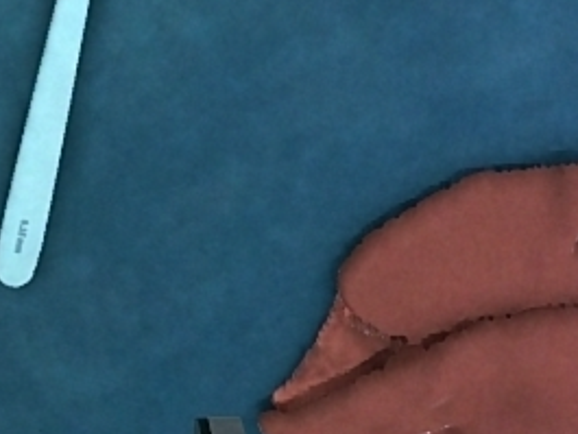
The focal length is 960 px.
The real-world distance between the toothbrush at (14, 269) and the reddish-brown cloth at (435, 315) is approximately 150 millimetres.
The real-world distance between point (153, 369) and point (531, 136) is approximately 157 millimetres.
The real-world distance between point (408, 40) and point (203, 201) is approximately 86 millimetres.
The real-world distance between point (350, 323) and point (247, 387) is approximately 47 millimetres.
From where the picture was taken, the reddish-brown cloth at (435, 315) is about 358 millimetres away.
